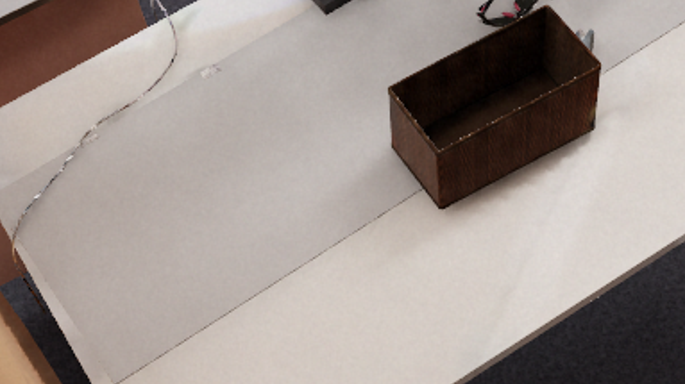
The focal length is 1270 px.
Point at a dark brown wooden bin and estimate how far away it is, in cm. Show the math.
Position in the image: (471, 118)
Edges: (399, 156), (593, 54)
Size in pixels = sqrt((593 - 399)^2 + (156 - 54)^2) = 219 px
Real size: about 30.8 cm
Depth = focal length * real size / size in pixels = 1270 * 30.8 / 219 = 178.6 cm
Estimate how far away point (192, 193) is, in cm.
186.1
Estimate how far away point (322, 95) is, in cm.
192.6
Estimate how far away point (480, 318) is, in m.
1.731
